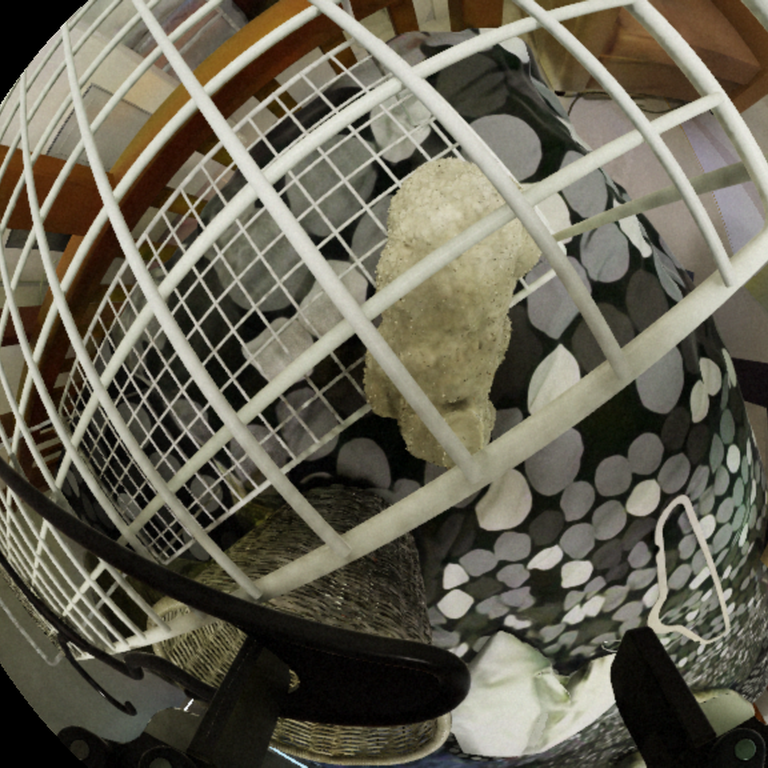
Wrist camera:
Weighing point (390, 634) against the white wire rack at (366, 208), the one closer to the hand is point (390, 634).
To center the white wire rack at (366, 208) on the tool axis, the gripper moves 52 millimetres to the left and 154 millimetres up.
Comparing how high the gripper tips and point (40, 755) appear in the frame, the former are higher.
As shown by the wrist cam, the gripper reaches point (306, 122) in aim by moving up.
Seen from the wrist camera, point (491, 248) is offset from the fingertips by 20 millimetres to the right.
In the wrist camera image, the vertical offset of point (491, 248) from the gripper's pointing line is 111 millimetres up.
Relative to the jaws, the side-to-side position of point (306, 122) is 150 millimetres to the left.
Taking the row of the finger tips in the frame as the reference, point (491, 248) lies above it.
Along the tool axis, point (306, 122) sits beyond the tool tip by 290 millimetres.
